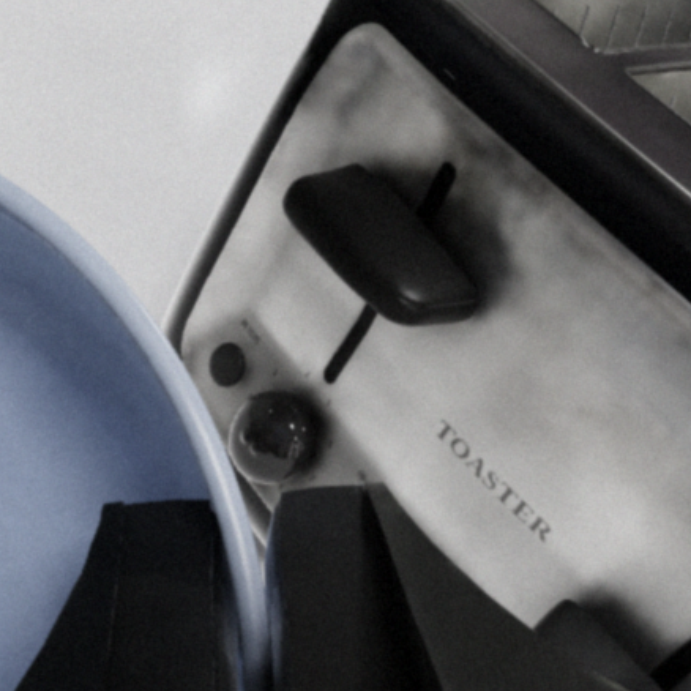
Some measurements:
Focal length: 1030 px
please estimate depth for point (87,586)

The scene depth at point (87,586) is 10.2 cm.

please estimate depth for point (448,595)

The scene depth at point (448,595) is 9.0 cm.

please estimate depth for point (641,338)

The scene depth at point (641,338) is 22.2 cm.

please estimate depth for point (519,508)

The scene depth at point (519,508) is 25.5 cm.

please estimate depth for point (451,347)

The scene depth at point (451,347) is 25.7 cm.

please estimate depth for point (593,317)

The scene depth at point (593,317) is 22.9 cm.

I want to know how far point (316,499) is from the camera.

In camera coordinates, point (316,499) has a depth of 11.6 cm.

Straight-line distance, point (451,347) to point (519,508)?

Measured in 3D, the distance from point (451,347) to point (519,508) is 4.2 cm.

